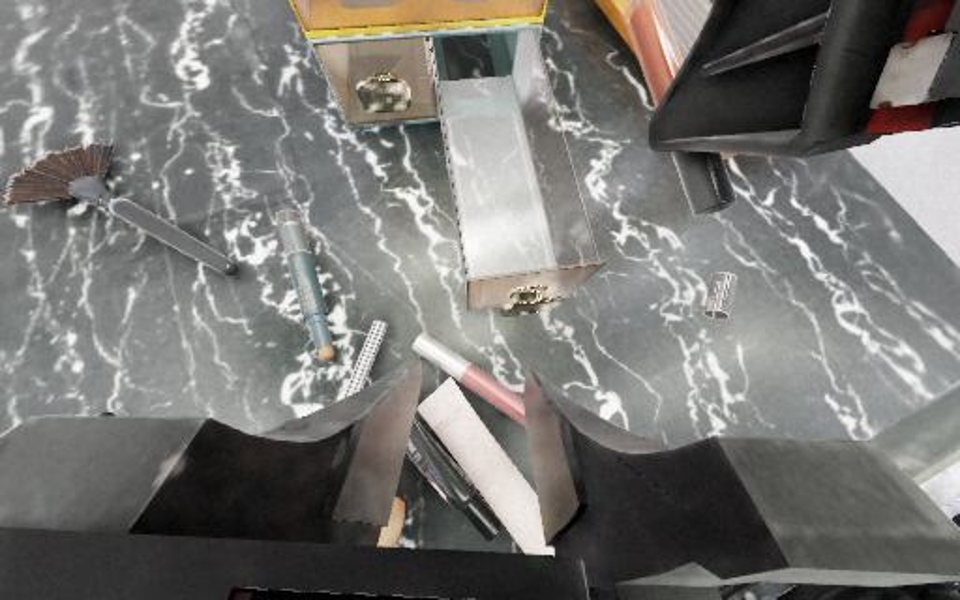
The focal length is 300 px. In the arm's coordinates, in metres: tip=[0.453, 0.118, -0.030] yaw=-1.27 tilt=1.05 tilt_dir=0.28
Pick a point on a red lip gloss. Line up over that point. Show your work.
Red lip gloss: pixel (488, 389)
Spot straight below the gripper: (470, 367)
Error right in the image: about 0.013 m
Error up in the image: about -0.013 m
Image right, in the arm's axes = (cos(yaw), sin(yaw)) = (cos(-1.27), sin(-1.27)) = (0.296, -0.955)
Image up, in the arm's axes = (-sin(yaw), cos(yaw)) = (0.955, 0.296)
Move = error right * image right + error up * image up = 0.013 * (0.296, -0.955) + (-0.013) * (0.955, 0.296) = (-0.009, -0.016) m
New position = tip + move = (0.453, 0.118) + (-0.009, -0.016) = (0.444, 0.102) m
Distance to move = sqrt((-0.009)^2 + (-0.016)^2) = 0.018 m
Lined up before the move (within 0.02 m)? 0.018 < 0.02, so yes
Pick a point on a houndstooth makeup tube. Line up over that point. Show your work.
Houndstooth makeup tube: pixel (375, 336)
Spot straight below the gripper: (470, 367)
Error right in the image: about -0.067 m
Error up in the image: about 0.019 m
Image right, in the arm's axes = (cos(yaw), sin(yaw)) = (cos(-1.27), sin(-1.27)) = (0.296, -0.955)
Image up, in the arm's axes = (-sin(yaw), cos(yaw)) = (0.955, 0.296)
Move = error right * image right + error up * image up = -0.067 * (0.296, -0.955) + 0.019 * (0.955, 0.296) = (-0.002, 0.070) m
New position = tip + move = (0.453, 0.118) + (-0.002, 0.070) = (0.451, 0.188) m
Distance to move = sqrt((-0.002)^2 + 0.070^2) = 0.070 m
Lined up before the move (within 0.02 m)? 0.070 >= 0.02, so no
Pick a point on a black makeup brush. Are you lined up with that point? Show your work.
Black makeup brush: pixel (59, 169)
Spot straight below the gripper: (470, 367)
Error right in the image: about -0.331 m
Error up in the image: about 0.140 m
Image right, in the arm's axes = (cos(yaw), sin(yaw)) = (cos(-1.27), sin(-1.27)) = (0.296, -0.955)
Image up, in the arm's axes = (-sin(yaw), cos(yaw)) = (0.955, 0.296)
Move = error right * image right + error up * image up = -0.331 * (0.296, -0.955) + 0.140 * (0.955, 0.296) = (0.036, 0.358) m
New position = tip + move = (0.453, 0.118) + (0.036, 0.358) = (0.489, 0.476) m
Distance to move = sqrt(0.036^2 + 0.358^2) = 0.360 m
Lined up (within 0.02 m)? 0.360 >= 0.02, so no
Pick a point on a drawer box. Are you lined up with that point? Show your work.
Drawer box: pixel (490, 55)
Spot straight below the gripper: (470, 367)
Error right in the image: about 0.006 m
Error up in the image: about 0.272 m
Image right, in the arm's axes = (cos(yaw), sin(yaw)) = (cos(-1.27), sin(-1.27)) = (0.296, -0.955)
Image up, in the arm's axes = (-sin(yaw), cos(yaw)) = (0.955, 0.296)
Move = error right * image right + error up * image up = 0.006 * (0.296, -0.955) + 0.272 * (0.955, 0.296) = (0.262, 0.075) m
New position = tip + move = (0.453, 0.118) + (0.262, 0.075) = (0.715, 0.193) m
Distance to move = sqrt(0.262^2 + 0.075^2) = 0.273 m
Lined up (within 0.02 m)? 0.273 >= 0.02, so no
